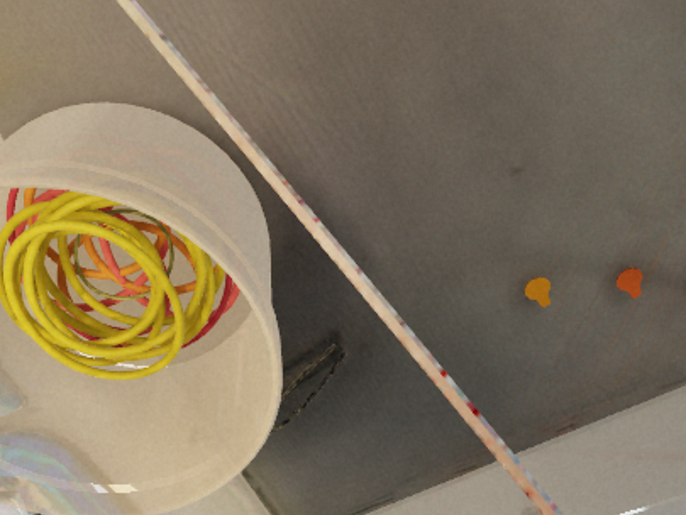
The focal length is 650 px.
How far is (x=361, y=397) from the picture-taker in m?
0.165

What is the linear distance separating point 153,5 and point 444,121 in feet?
0.195

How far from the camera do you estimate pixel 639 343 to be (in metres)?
0.167

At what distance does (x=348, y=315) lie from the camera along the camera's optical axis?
0.154m

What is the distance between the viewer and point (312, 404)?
6.47 inches

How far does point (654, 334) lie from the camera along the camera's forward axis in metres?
0.166

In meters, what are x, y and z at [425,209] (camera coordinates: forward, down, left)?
(0.144, -0.010, -0.017)

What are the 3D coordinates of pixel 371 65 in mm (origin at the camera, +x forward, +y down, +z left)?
(130, -36, -5)

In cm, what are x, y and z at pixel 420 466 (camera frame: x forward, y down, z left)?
(17.8, 5.9, -2.2)

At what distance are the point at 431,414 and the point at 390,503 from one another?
0.034 metres

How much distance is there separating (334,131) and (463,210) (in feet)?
0.110

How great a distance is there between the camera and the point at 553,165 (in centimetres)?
14.4

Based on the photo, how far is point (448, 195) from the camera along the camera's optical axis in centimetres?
14.4

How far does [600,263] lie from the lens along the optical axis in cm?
15.6

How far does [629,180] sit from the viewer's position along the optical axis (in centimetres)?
14.7

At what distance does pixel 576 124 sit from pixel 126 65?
0.294ft
